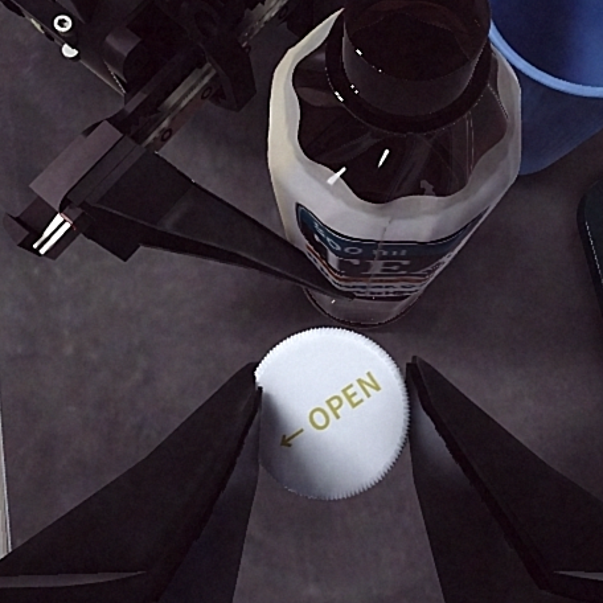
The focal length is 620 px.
**Question:** Point (197, 291) — depth in cm?
**Answer:** Measured from the camera, point (197, 291) is 30.6 centimetres away.

**Question:** Find the distance between point (188, 262) and point (197, 291). Give it in cm.
**Answer:** Point (188, 262) and point (197, 291) are 1.6 centimetres apart.

**Question:** How far away from the viewer does point (191, 394) sit in cm?
**Answer:** The z-distance from the camera to point (191, 394) is 29.8 centimetres.

**Question:** dist point (601, 491) to point (68, 393) in cm?
**Answer:** The direct distance between point (601, 491) and point (68, 393) works out to 24.9 centimetres.

**Question:** Estimate the distance between the camera and point (601, 491). Give it in cm.
**Answer:** The camera is separated from point (601, 491) by 28.0 centimetres.

**Question:** What distance separates point (68, 393) from the camera in cm?
**Answer:** Relative to the camera, point (68, 393) sits at a depth of 30.2 centimetres.

**Question:** How much is the distance from point (191, 394) to point (597, 352) in cm?
**Answer:** The real-world distance between point (191, 394) and point (597, 352) is approximately 19.2 centimetres.

**Question:** what depth is point (597, 352) at
Give it in cm.
**Answer:** From where the picture was taken, point (597, 352) is about 29.0 centimetres away.

